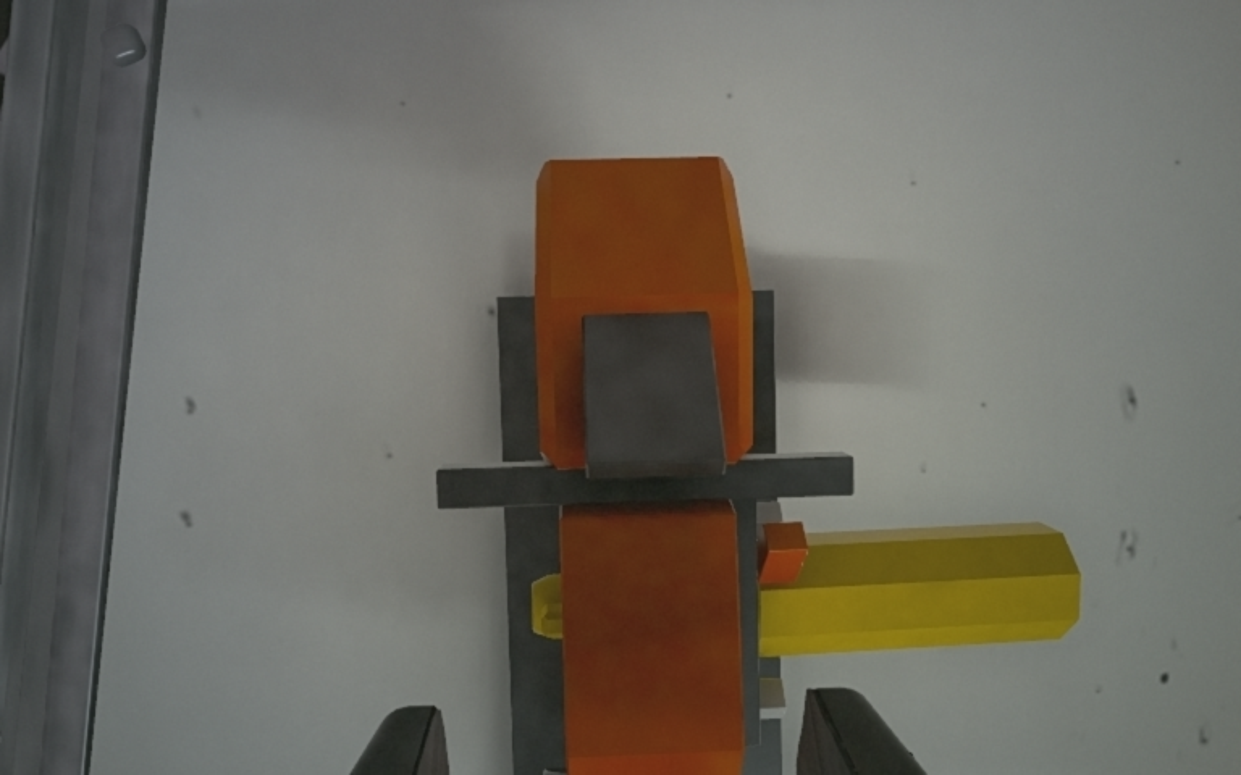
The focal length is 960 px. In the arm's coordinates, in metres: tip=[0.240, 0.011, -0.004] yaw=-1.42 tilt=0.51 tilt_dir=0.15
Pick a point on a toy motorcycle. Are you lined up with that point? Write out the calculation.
Toy motorcycle: at (655, 693)
Spot straight below the gripper: (617, 692)
Error right in the image ≈ 0.004 m
Error up in the image ≈ -0.001 m
Image right, in the arm's axes = (cos(yaw), sin(yaw)) = (cos(-1.42), sin(-1.42)) = (0.150, -0.989)
Image up, in the arm's axes = (-sin(yaw), cos(yaw)) = (0.989, 0.150)
Move = error right × image right + error up × image up = 0.004 × (0.150, -0.989) + (-0.001) × (0.989, 0.150) = (0.000, -0.004) m
New position = tip + move = (0.240, 0.011) + (0.000, -0.004) = (0.240, 0.007) m
Distance to move = √(0.000² + (-0.004)²) = 0.004 m
Lined up (within 0.02 m)? 0.004 < 0.02, so yes
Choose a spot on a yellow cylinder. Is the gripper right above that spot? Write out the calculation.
Yellow cylinder: at (986, 567)
Spot straight below the gripper: (617, 692)
Error right in the image ≈ 0.059 m
Error up in the image ≈ 0.005 m
Image right, in the arm's axes = (cos(yaw), sin(yaw)) = (cos(-1.42), sin(-1.42)) = (0.150, -0.989)
Image up, in the arm's axes = (-sin(yaw), cos(yaw)) = (0.989, 0.150)
Move = error right × image right + error up × image up = 0.059 × (0.150, -0.989) + 0.005 × (0.989, 0.150) = (0.014, -0.058) m
New position = tip + move = (0.240, 0.011) + (0.014, -0.058) = (0.254, -0.047) m
Distance to move = √(0.014² + (-0.058)²) = 0.060 m
Lined up (within 0.02 m)? 0.060 ≥ 0.02, so no
